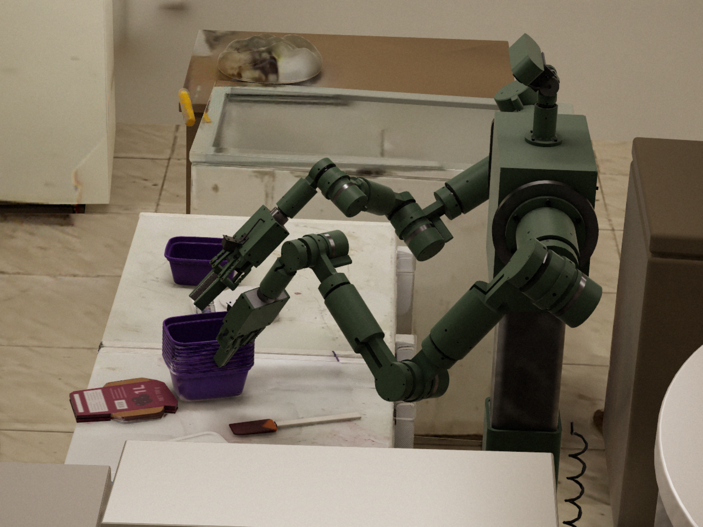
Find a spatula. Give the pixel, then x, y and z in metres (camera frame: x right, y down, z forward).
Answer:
[240,430], at (-0.209, 0.315, 4.021)

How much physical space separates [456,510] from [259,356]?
1832 mm

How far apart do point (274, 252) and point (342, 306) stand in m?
1.044

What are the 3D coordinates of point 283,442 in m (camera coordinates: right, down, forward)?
(-0.128, 0.335, 4.001)

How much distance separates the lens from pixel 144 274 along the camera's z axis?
4674 millimetres

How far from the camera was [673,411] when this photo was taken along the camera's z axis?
2711 millimetres

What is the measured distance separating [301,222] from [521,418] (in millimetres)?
1018

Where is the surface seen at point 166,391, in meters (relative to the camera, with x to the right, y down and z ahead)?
(-0.358, 0.247, 4.142)

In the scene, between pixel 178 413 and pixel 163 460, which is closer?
pixel 163 460

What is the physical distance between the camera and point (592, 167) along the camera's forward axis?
3855 millimetres

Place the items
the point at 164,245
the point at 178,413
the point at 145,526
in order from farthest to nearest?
the point at 164,245 > the point at 178,413 > the point at 145,526

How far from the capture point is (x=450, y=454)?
2642mm

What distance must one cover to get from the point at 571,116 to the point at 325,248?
593 mm

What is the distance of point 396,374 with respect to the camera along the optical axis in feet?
12.221

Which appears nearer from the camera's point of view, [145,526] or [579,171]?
[145,526]

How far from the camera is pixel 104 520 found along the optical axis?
2.493m

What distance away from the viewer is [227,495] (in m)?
2.546

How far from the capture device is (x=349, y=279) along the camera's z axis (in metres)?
4.686
